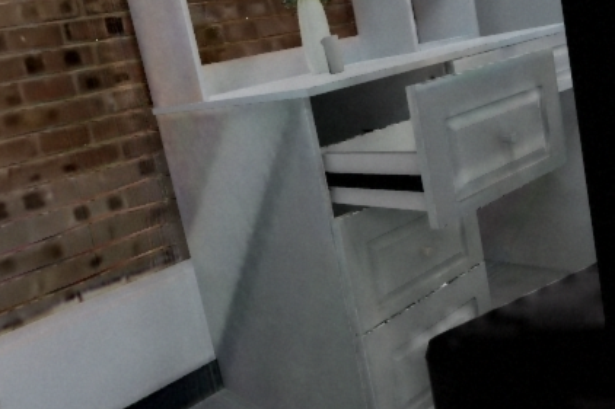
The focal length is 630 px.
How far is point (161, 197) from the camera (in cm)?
162.0
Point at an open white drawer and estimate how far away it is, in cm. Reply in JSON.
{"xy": [442, 162], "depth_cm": 94.6}
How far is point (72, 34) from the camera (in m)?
1.477
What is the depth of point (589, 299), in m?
1.193
